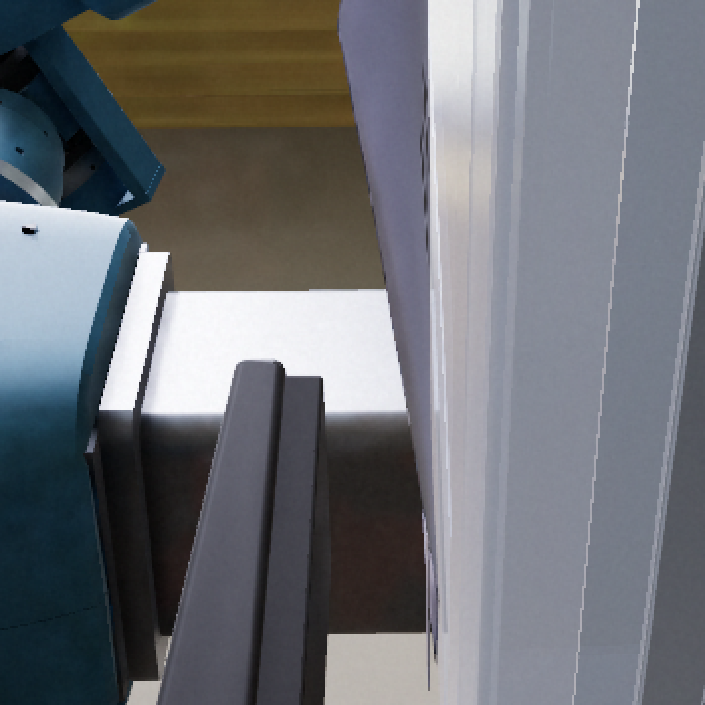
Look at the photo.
**Question:** Out of pixel (381, 565) and the clear plastic lid @ (543, 4), which is closer in?
**Answer:** The clear plastic lid @ (543, 4)

**Question:** camera to pixel (220, 492) distance pls
Give it in inches.
**Answer:** Approx. 4.8 in

**Question:** How far would I have to move to get from pixel (381, 565) to the clear plastic lid @ (543, 4) in a straight line? Give it in inches.
**Answer:** Approx. 25.0 in

